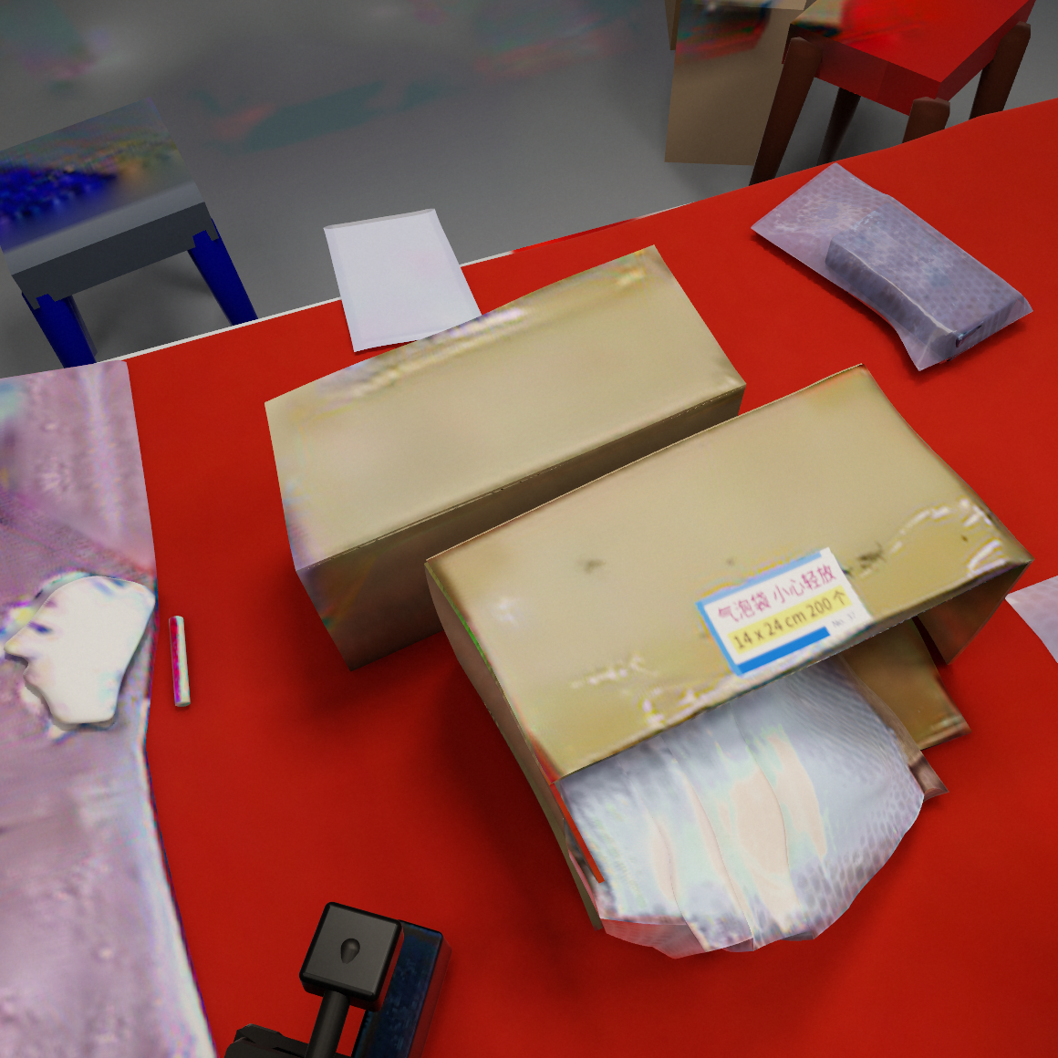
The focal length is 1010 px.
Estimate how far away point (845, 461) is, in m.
0.658
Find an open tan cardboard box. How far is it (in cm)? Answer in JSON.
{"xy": [700, 544], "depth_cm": 63.3}
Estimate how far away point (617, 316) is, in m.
0.730
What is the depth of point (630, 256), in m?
0.755
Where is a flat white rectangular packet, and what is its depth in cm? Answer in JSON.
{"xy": [395, 267], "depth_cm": 98.5}
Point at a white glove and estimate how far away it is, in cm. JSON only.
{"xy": [75, 627], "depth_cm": 81.8}
